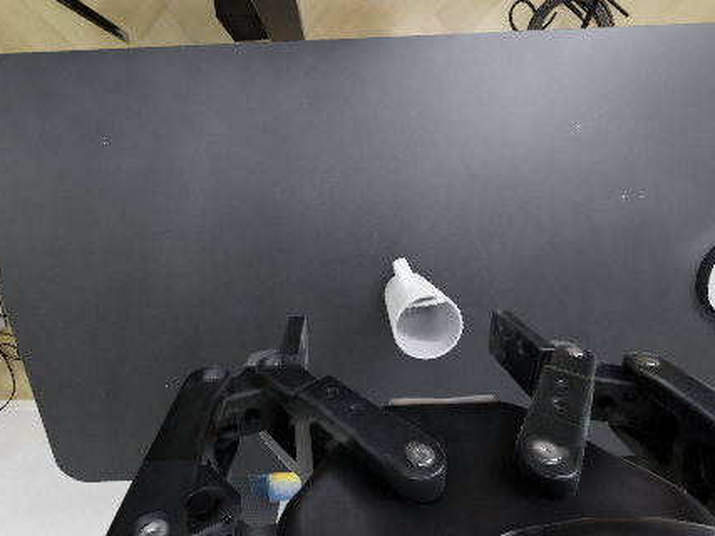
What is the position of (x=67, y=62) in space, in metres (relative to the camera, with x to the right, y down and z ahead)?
(-0.379, -0.268, 0.422)

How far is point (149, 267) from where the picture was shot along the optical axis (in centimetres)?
50.1

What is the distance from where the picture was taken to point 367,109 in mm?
465

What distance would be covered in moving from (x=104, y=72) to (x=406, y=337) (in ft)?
1.744

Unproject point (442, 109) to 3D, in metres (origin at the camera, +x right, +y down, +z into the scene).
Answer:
(0.116, -0.217, 0.472)

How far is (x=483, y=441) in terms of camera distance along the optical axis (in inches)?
3.18

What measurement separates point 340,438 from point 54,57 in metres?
0.606

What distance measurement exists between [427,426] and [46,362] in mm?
701

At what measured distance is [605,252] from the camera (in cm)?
54.5

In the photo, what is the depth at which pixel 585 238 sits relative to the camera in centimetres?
53.7

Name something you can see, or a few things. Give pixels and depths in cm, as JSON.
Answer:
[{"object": "white mug", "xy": [436, 339], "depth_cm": 45.6}]

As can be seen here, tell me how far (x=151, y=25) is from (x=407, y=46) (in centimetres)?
105.1

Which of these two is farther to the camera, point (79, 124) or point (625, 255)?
point (625, 255)

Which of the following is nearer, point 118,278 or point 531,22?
point 118,278

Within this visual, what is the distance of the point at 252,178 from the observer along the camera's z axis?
47.7 cm

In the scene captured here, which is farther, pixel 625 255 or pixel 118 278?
pixel 625 255

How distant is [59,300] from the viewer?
1.654ft

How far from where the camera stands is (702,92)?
1.613ft
